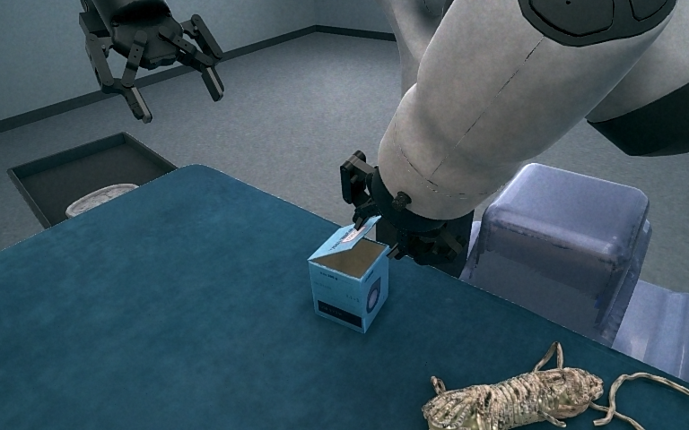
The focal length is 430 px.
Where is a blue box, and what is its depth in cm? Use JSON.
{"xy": [361, 263], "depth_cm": 54.4}
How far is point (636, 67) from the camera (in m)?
0.229
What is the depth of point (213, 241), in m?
0.667
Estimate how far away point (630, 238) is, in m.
0.587
